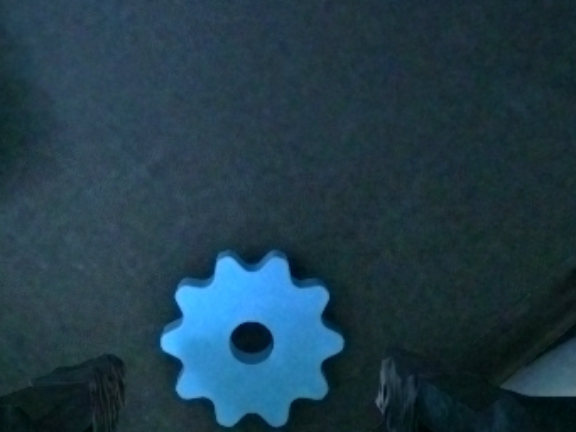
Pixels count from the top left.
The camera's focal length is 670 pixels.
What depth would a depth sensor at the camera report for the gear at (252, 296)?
0.20 m
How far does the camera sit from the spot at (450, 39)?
0.20 m
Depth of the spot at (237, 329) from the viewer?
0.21 m
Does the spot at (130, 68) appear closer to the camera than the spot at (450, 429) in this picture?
No
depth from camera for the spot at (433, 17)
0.19 m
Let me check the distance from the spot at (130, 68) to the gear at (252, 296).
0.08 m
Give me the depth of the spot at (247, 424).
0.21 m
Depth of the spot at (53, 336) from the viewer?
0.21 m
